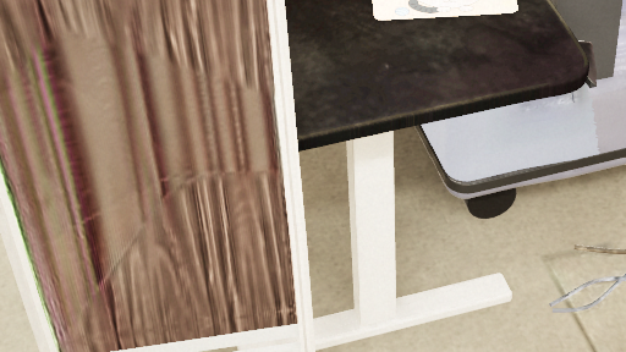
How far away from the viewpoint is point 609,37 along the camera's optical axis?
274.6cm

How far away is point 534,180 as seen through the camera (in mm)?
2988

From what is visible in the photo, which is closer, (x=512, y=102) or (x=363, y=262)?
(x=512, y=102)

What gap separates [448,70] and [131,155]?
570 millimetres

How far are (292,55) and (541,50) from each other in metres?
0.434

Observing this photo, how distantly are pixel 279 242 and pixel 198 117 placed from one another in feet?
1.023

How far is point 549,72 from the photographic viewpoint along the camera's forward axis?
231.7 cm

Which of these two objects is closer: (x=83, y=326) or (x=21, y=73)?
(x=21, y=73)

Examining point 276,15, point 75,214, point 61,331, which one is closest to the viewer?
point 276,15

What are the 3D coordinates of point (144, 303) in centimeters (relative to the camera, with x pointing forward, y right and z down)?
(238.6, -29.6, 22.5)

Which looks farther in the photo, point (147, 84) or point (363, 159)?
point (363, 159)

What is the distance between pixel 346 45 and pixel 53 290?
0.666m

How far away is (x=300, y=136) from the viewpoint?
2231 millimetres

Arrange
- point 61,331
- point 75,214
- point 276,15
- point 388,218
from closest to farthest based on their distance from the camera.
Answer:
point 276,15 < point 75,214 < point 61,331 < point 388,218

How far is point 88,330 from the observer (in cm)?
240.7

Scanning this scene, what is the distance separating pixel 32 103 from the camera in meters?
2.067

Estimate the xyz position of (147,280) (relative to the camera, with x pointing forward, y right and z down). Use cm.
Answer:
(235.0, -28.7, 18.1)

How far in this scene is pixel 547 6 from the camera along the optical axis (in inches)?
96.67

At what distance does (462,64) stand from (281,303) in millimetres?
535

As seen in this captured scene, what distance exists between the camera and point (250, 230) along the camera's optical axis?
230.1cm

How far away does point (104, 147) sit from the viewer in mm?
2149

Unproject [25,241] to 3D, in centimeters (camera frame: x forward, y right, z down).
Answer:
(224.3, -47.6, 10.8)

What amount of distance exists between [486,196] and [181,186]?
1.040 meters
